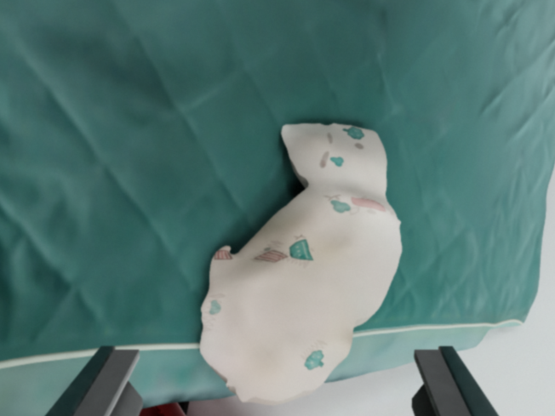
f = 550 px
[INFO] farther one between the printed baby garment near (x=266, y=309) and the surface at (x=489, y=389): The surface at (x=489, y=389).
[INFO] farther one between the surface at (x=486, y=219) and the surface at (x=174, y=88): The surface at (x=486, y=219).
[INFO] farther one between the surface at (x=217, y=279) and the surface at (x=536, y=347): The surface at (x=536, y=347).
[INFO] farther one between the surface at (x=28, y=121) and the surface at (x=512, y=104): The surface at (x=512, y=104).
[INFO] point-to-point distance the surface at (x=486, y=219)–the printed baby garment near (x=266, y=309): 0.276 m.
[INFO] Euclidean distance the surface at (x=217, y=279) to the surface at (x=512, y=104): 0.332 m.
